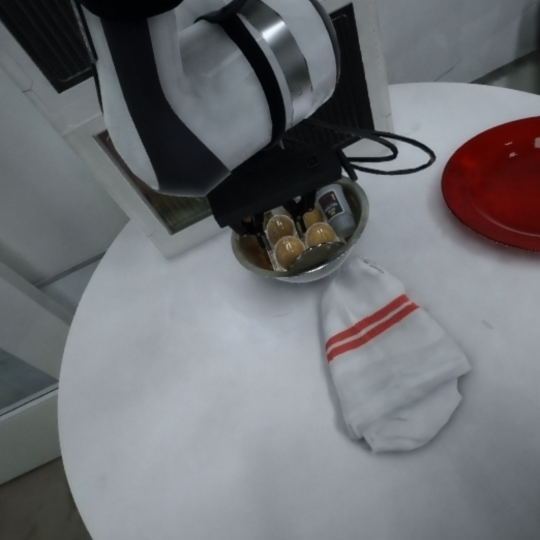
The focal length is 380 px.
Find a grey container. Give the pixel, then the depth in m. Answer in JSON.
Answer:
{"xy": [331, 209], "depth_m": 0.526}

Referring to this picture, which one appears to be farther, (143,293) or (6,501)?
(6,501)

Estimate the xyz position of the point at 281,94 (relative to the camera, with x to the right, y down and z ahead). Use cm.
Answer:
(0.8, -11.8, 25.2)

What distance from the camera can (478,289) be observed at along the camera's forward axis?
462 millimetres

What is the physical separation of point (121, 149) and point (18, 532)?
1.58 m

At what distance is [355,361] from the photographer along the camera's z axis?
0.44 m

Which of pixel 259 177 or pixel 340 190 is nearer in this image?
pixel 259 177

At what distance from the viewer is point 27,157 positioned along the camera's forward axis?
83.5 cm

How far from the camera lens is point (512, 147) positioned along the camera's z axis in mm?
561

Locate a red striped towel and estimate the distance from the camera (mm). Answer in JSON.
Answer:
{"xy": [393, 387], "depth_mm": 395}

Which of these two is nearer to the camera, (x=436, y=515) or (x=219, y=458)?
(x=436, y=515)

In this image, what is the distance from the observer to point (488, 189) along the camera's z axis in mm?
542

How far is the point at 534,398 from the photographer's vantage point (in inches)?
14.82

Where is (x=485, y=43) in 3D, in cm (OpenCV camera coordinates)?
(53.7, -56.4, 92.2)

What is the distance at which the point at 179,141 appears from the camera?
22.8 centimetres

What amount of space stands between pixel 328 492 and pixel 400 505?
0.07 meters

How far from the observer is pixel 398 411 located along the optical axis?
391 mm

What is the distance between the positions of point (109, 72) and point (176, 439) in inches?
16.67

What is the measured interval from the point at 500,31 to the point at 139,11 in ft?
3.56
